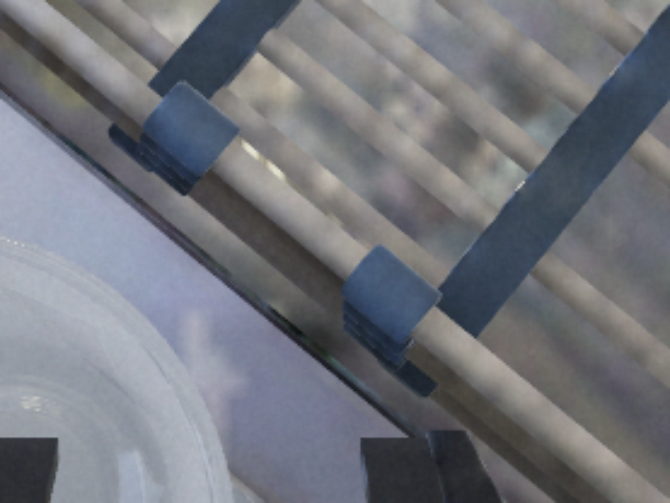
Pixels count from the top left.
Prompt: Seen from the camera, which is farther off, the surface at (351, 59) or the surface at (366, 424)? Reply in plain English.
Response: Looks like the surface at (351, 59).

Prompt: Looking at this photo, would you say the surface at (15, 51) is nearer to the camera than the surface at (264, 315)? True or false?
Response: false

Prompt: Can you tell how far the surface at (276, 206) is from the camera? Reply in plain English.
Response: Around 11.0 inches.

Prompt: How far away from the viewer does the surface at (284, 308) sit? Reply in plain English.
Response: It's 18.3 inches away.

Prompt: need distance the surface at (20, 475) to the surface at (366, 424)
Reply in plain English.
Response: Somewhere around 4.3 inches.

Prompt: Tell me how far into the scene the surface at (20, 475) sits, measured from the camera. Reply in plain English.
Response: The camera is 6.5 inches from the surface at (20, 475).

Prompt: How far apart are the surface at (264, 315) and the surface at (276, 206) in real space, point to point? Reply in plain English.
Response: The distance is about 0.9 inches.

